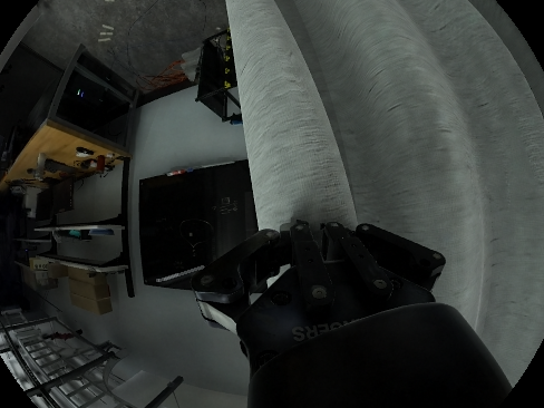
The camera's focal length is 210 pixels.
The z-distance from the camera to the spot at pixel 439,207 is 15 cm.
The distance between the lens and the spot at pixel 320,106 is 15 cm.
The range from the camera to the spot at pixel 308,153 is 14 cm.
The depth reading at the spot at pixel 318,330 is 6 cm.
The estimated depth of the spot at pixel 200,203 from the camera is 143 cm.
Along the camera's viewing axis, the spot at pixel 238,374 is 124 cm out.
